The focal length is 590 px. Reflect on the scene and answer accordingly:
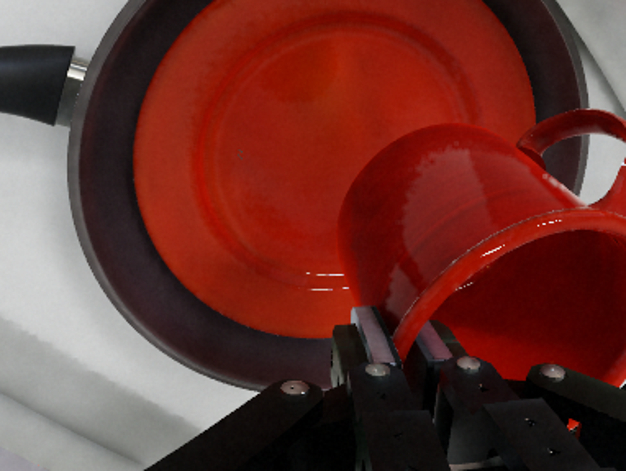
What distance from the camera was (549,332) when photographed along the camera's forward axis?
0.665ft

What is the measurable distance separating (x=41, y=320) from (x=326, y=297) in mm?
207

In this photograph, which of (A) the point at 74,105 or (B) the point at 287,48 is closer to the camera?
(A) the point at 74,105

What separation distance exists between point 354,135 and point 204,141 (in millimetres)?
94

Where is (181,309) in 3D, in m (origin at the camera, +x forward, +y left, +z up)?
(0.380, 0.087, -0.049)

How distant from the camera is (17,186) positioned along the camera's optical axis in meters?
0.342

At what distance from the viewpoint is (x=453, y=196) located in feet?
0.524

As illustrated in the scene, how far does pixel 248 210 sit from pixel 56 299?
152 mm

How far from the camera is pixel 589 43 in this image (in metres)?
0.368

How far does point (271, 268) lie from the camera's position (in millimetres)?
397

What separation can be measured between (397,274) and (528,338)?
3.20 inches

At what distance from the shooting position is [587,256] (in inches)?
7.41

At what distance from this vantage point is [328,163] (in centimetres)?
37.2

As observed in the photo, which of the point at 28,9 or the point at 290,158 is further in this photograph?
the point at 290,158

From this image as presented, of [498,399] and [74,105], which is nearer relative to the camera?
[498,399]

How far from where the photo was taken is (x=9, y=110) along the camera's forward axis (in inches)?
10.40

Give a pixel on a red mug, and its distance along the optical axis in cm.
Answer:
(479,215), 14.8 cm

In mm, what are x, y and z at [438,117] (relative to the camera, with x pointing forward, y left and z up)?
(374, -82, 76)
